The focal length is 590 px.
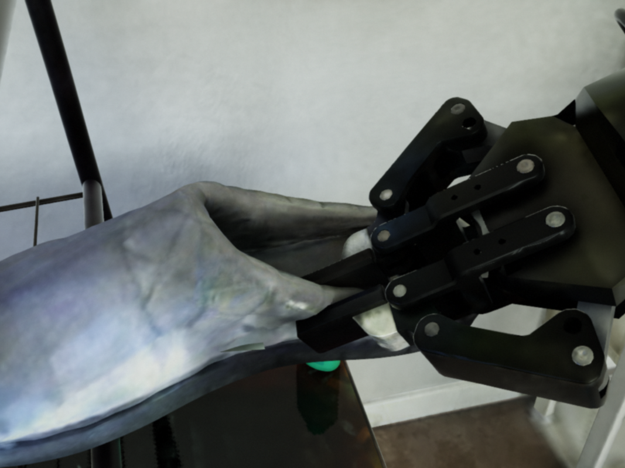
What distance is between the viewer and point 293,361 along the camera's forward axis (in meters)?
0.260

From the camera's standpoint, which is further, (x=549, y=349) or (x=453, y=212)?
(x=453, y=212)

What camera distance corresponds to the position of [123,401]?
22.5 cm

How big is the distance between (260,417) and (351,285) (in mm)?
257

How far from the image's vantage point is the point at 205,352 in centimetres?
23.6

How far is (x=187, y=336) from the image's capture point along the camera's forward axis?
0.224 metres

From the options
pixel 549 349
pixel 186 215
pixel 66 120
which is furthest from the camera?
pixel 66 120

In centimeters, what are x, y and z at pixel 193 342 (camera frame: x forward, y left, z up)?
(22.8, 4.6, -4.1)

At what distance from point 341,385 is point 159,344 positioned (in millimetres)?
282

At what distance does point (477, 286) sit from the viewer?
0.208 metres

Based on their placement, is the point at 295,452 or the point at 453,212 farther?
the point at 295,452

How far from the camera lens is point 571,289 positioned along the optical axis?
0.620 ft

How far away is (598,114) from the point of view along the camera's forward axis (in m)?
0.189

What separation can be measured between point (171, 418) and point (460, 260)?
328 millimetres

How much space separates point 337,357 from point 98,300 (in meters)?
0.105

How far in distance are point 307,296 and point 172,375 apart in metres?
0.063

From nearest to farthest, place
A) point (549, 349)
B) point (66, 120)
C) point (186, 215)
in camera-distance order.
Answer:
1. point (549, 349)
2. point (186, 215)
3. point (66, 120)

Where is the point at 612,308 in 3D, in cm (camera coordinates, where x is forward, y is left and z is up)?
(18.6, -9.5, -2.3)

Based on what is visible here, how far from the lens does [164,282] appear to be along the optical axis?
20.9 cm

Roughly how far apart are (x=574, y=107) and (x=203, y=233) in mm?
145

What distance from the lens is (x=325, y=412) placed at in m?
0.460

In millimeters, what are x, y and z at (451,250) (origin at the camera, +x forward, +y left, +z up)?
(207, -49, -6)

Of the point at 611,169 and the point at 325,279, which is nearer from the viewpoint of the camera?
the point at 611,169
